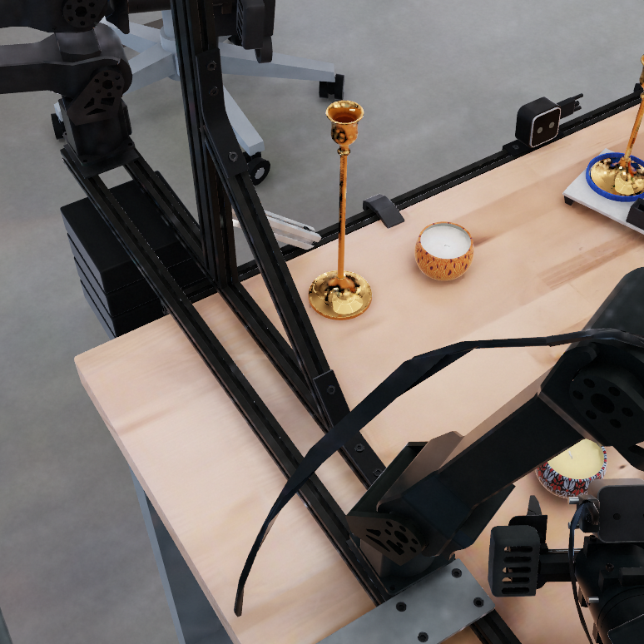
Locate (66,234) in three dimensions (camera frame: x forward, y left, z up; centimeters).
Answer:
(225.8, 59.3, 20.3)

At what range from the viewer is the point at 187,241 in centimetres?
104.8

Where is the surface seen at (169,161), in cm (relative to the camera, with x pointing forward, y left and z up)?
(242.2, 37.9, 39.6)

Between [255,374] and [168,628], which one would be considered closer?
[255,374]

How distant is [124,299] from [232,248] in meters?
0.191

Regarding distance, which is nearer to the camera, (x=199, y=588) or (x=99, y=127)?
(x=99, y=127)

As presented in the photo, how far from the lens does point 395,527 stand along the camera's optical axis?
0.687 metres

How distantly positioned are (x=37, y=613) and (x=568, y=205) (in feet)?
3.743

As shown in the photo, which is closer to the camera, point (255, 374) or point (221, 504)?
point (221, 504)

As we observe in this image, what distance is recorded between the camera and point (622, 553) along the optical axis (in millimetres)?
705

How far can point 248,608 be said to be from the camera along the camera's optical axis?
802 millimetres

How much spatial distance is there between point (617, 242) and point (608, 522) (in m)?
0.461

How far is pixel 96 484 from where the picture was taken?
1832 mm

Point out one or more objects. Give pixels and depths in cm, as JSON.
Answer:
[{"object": "gold candle holder", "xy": [612, 178], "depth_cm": 110.0}, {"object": "orange candle", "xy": [454, 250], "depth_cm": 102.8}]

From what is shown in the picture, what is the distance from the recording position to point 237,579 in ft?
2.686

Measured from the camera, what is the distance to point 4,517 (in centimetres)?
178.6

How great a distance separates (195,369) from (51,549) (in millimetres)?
936

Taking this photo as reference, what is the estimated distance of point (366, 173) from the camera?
239.9cm
